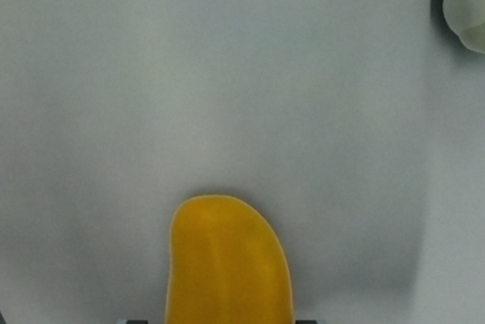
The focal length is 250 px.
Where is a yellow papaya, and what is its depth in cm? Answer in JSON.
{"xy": [223, 313], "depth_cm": 10.4}
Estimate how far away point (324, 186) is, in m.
0.13
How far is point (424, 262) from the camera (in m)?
0.14
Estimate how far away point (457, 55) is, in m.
0.11
